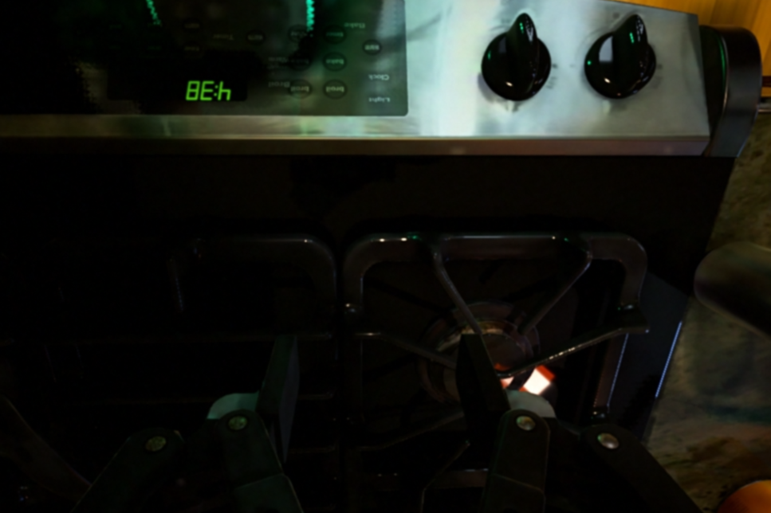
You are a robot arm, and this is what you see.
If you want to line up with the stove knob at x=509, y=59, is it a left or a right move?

right

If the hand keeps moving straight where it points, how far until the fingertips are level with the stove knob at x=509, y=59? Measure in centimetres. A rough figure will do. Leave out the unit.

22

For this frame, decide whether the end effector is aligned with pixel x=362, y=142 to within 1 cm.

No.

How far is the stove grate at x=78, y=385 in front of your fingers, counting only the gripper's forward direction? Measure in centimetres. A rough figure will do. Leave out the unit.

13

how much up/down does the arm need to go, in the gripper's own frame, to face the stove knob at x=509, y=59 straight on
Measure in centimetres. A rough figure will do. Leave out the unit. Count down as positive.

-8

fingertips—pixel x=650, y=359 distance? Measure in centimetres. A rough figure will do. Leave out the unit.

35

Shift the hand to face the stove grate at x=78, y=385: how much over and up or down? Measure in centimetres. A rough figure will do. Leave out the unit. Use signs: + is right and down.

(-22, +13)

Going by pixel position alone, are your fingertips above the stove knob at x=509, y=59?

No.

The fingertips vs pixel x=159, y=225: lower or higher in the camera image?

Lower.

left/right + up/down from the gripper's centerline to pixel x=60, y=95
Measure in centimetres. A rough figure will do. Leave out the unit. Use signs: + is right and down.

(-21, -6)

